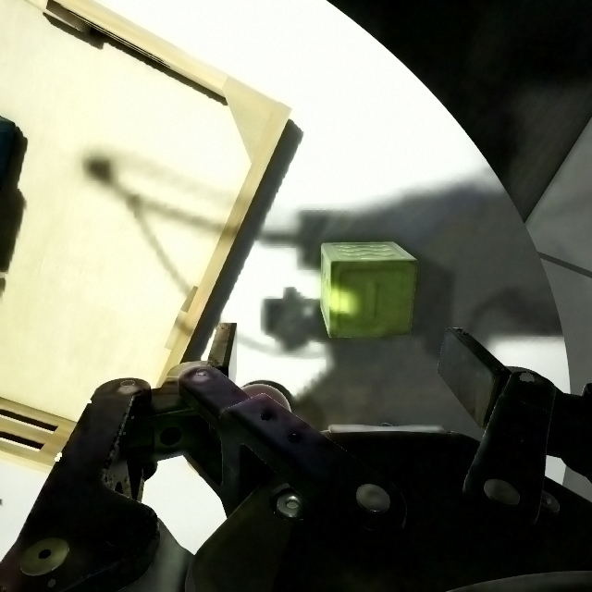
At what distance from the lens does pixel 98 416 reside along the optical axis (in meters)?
0.088

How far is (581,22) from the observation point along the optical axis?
89.4 cm

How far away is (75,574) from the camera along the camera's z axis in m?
0.057

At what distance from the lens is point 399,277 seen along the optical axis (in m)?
0.250

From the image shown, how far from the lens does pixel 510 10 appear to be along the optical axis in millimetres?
878

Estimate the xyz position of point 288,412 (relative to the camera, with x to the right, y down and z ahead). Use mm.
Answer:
(-2, 26, 88)

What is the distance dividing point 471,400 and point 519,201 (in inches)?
42.09

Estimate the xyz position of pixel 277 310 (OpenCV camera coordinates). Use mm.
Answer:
(-14, 11, 311)

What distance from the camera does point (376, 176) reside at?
11.02 inches

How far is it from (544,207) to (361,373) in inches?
36.45

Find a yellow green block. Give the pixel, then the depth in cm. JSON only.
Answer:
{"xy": [363, 293], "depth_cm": 25.3}

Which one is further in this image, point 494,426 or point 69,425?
point 69,425

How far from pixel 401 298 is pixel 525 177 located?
96.1 cm

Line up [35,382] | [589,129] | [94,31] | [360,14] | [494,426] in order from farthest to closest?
[589,129]
[360,14]
[35,382]
[94,31]
[494,426]

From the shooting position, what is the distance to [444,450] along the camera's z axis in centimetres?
8.9

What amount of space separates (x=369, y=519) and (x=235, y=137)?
247 mm

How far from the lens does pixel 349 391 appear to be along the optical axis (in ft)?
1.118

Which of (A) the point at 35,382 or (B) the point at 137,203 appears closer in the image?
(B) the point at 137,203
